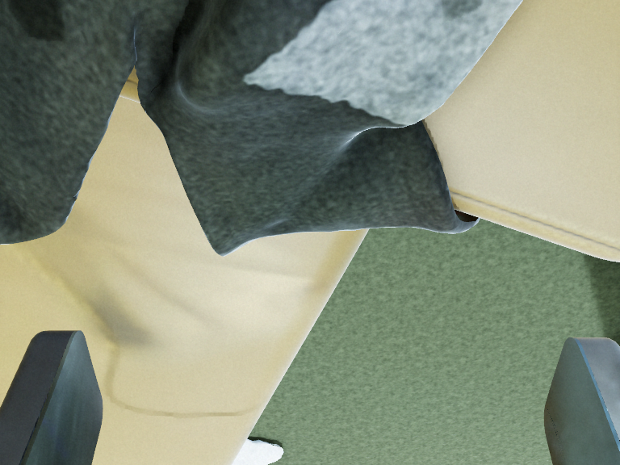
**Is the point at (407, 148) on the gripper's line, within 10 mm?**
No

**For alignment with the point at (115, 151), what lateral step should the arm take?**
Looks like 129 mm to the left.

**Measure how far the point at (587, 161) is from the gripper's fingertips.**
Something like 99 mm.

**Determine the axial distance between the fingertips and the point at (115, 151).**
299 mm.

**Still short of the point at (407, 148) after the jaws advance 40 mm straight ahead?**
Yes

